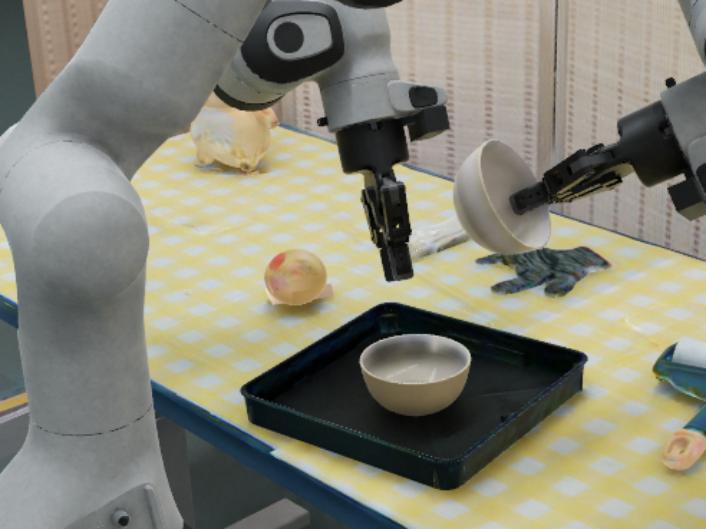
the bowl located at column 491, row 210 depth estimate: 5 feet
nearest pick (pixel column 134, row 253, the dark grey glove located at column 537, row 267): pixel column 134, row 253
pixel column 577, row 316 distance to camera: 6 feet
